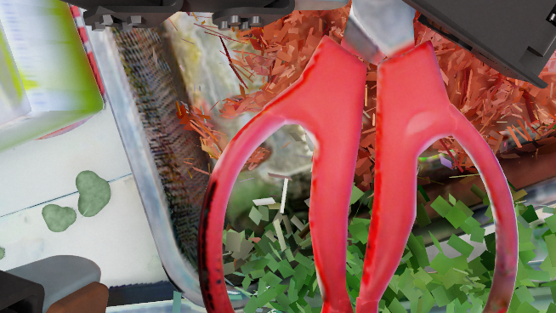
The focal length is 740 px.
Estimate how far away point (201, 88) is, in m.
0.373
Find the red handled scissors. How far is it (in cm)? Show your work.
Location: (411, 90)
Opposite edges: (244, 125), (507, 310)
Size in pixels = √((507 - 244)² + (310 - 125)²) = 322 px
Real size ≈ 10.2 cm
Depth = focal length × real size / size in pixels = 740 × 10.2 / 322 = 23.4 cm
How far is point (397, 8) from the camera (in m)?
0.241
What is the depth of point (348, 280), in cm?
30.4
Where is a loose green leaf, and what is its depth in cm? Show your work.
Location: (84, 182)
Opposite edges: (93, 172), (93, 216)
Size in pixels = 216 - 172 = 44 px
Real size ≈ 2.2 cm
Depth = focal length × real size / size in pixels = 740 × 2.2 / 44 = 37.0 cm
